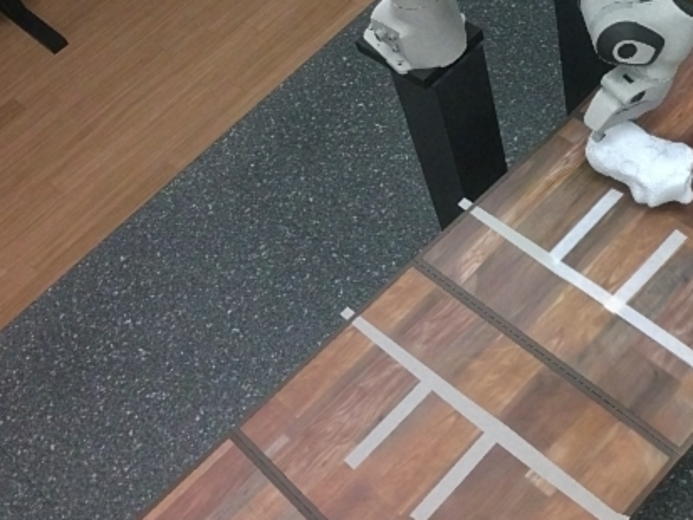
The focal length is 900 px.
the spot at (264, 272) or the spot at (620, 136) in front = the spot at (620, 136)
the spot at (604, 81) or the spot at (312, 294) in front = the spot at (604, 81)
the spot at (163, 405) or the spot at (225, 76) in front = the spot at (163, 405)
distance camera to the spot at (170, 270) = 277 centimetres
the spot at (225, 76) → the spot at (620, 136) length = 192 centimetres
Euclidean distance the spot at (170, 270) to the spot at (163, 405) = 45 centimetres
